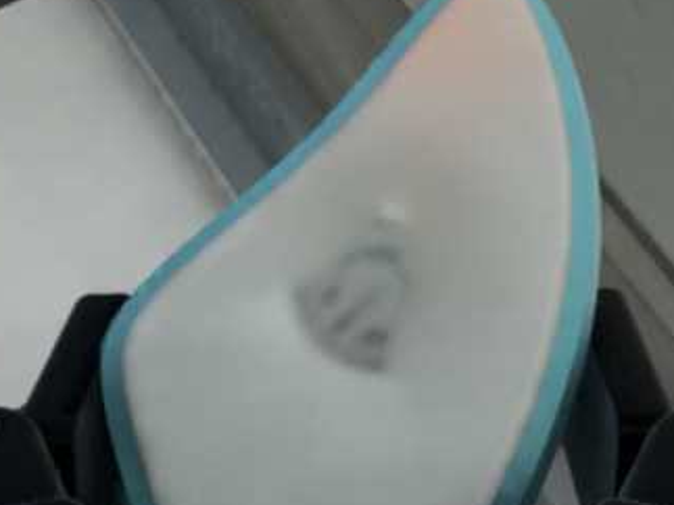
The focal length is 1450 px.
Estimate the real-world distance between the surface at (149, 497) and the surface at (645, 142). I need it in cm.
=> Approx. 17.5 centimeters
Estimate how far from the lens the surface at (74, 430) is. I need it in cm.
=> Approx. 14.3 centimeters
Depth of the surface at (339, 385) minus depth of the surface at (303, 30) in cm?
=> Approx. -26.4 centimeters
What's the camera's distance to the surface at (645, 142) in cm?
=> Approx. 29.6 centimeters
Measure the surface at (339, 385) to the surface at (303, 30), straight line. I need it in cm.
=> Approx. 27.5 centimeters
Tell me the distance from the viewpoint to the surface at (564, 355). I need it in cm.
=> Approx. 15.4 centimeters
